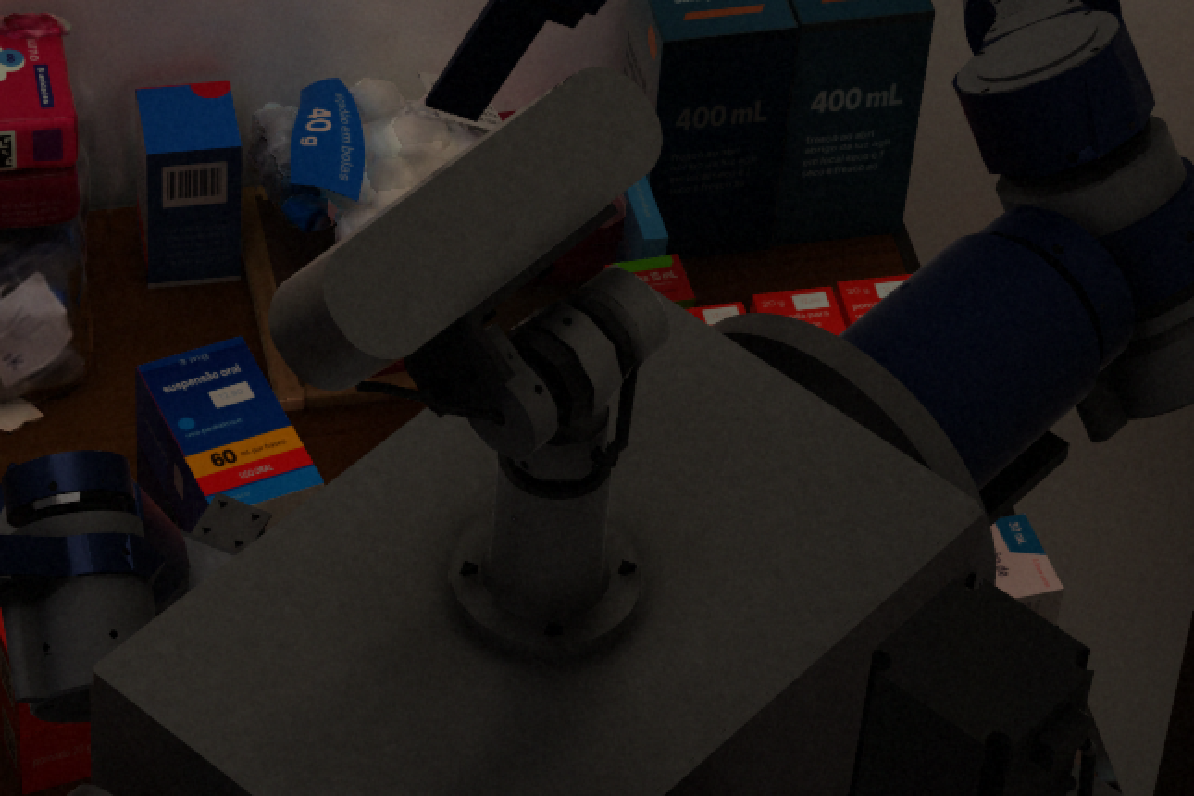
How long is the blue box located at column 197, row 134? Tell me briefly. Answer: 0.11 m, roughly.
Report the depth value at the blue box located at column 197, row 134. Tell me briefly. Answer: Estimated at 2.31 m.
